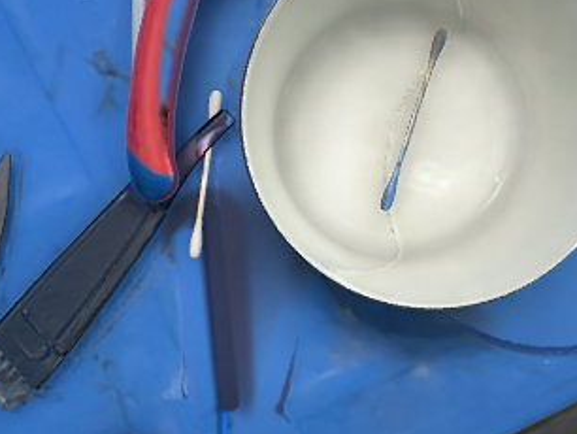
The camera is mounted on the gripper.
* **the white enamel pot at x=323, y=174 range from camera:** 24.3 centimeters
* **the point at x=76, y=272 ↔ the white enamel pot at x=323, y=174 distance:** 9.9 centimeters
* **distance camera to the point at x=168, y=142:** 22.7 centimeters
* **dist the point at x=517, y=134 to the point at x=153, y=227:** 13.9 centimeters
